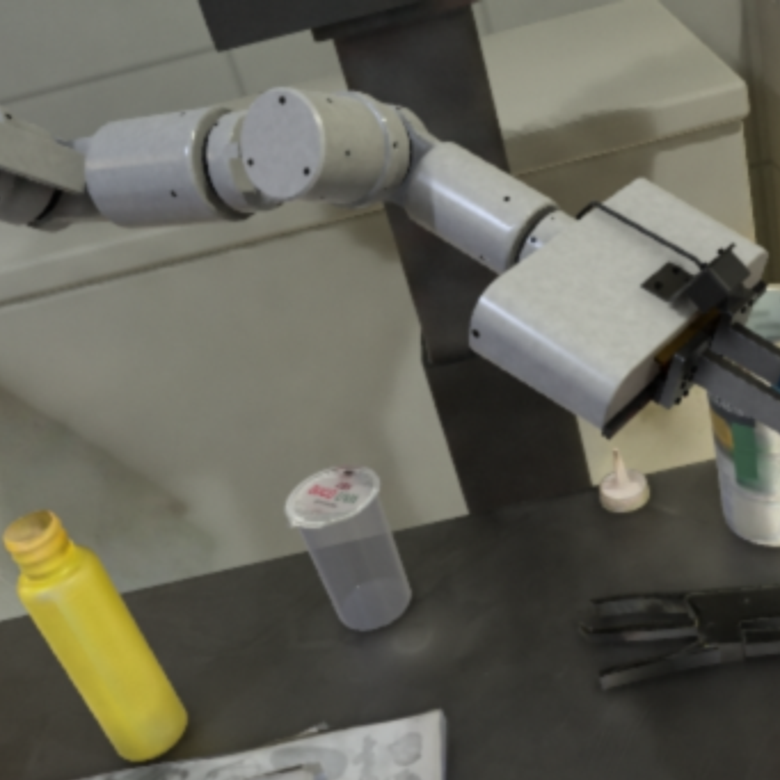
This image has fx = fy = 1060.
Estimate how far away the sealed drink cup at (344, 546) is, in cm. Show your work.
Real span ≈ 13.0 cm
Edge pixels: (323, 471), (368, 628)
Span in pixels = √((368 - 323)² + (628 - 471)²) = 163 px
Distance from the camera = focal length × real span / span in pixels = 1060 × 13.0 / 163 = 84.5 cm
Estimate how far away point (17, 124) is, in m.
0.690
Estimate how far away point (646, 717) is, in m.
0.716
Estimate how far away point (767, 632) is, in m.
0.734
